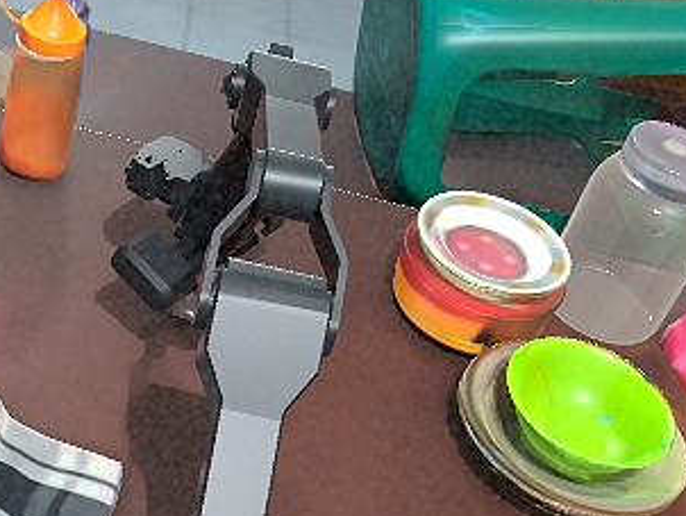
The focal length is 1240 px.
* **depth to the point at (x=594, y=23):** 1287 mm
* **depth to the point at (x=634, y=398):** 1101 mm
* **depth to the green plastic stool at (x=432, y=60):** 1282 mm
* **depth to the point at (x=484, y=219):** 1206 mm
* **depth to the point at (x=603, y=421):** 1107 mm
